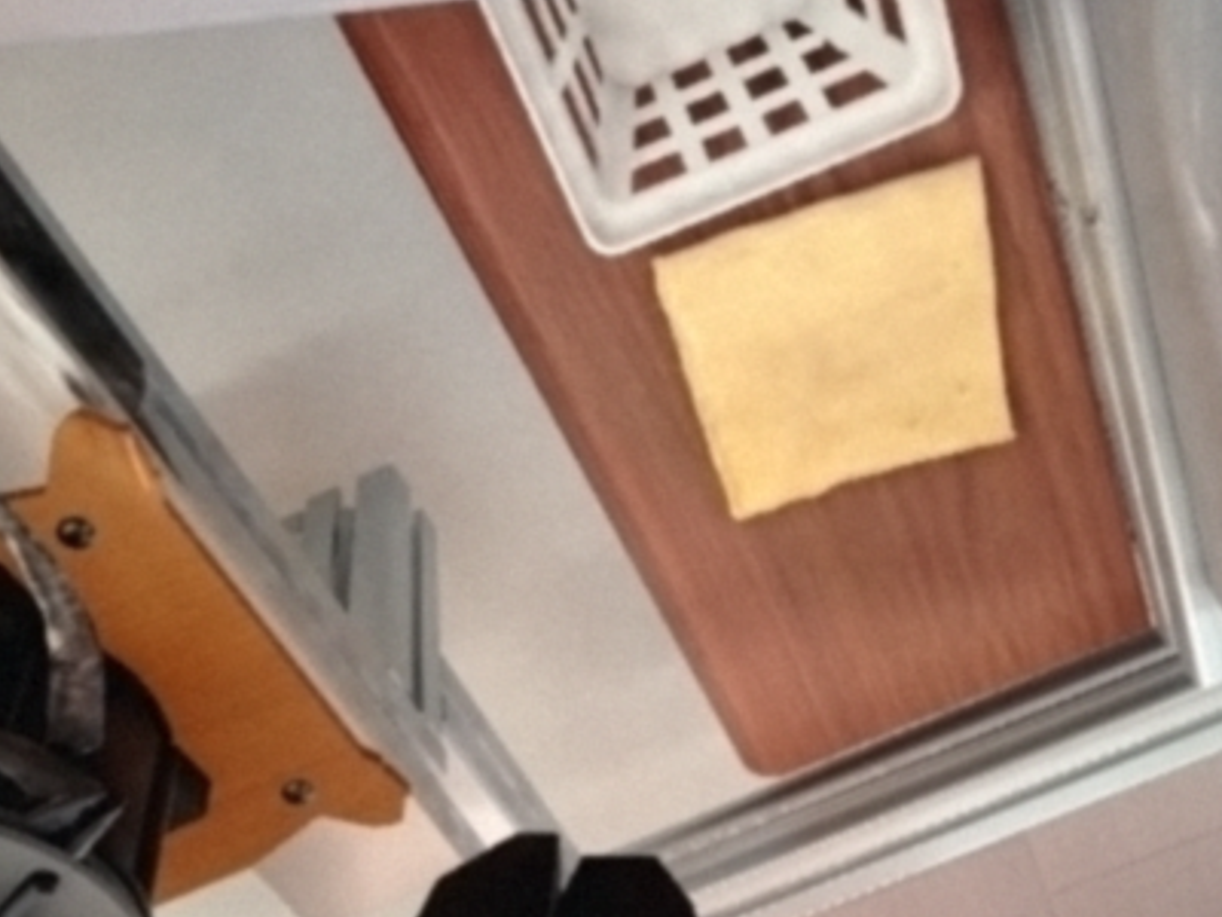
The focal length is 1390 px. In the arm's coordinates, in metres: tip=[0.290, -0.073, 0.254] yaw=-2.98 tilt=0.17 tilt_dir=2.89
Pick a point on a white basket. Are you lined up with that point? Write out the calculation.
White basket: pixel (633, 29)
Going straight down, the gripper lands at: (468, 52)
Offset right in the image ≈ 0.045 m
Offset up in the image ≈ 0.005 m
Image right, in the arm's axes = (cos(yaw), sin(yaw)) = (cos(-2.98), sin(-2.98)) = (-0.987, -0.161)
Image up, in the arm's axes = (-sin(yaw), cos(yaw)) = (0.161, -0.987)
Move = offset right · image right + offset up · image up = 0.045 · (-0.987, -0.161) + 0.005 · (0.161, -0.987) = (-0.044, -0.012) m
New position = tip + move = (0.290, -0.073) + (-0.044, -0.012) = (0.246, -0.085) m
Length of the move = √((-0.044)² + (-0.012)²) = 0.046 m
Lined up (within 0.02 m)? 0.046 ≥ 0.02, so no
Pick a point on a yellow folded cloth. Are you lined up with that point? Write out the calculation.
Yellow folded cloth: pixel (817, 405)
Going straight down, the gripper lands at: (468, 52)
Offset right in the image ≈ 0.103 m
Offset up in the image ≈ -0.114 m
Image right, in the arm's axes = (cos(yaw), sin(yaw)) = (cos(-2.98), sin(-2.98)) = (-0.987, -0.161)
Image up, in the arm's axes = (-sin(yaw), cos(yaw)) = (0.161, -0.987)
Move = offset right · image right + offset up · image up = 0.103 · (-0.987, -0.161) + (-0.114) · (0.161, -0.987) = (-0.120, 0.096) m
New position = tip + move = (0.290, -0.073) + (-0.120, 0.096) = (0.170, 0.023) m
Length of the move = √((-0.120)² + 0.096²) = 0.154 m
Lined up (within 0.02 m)? 0.154 ≥ 0.02, so no
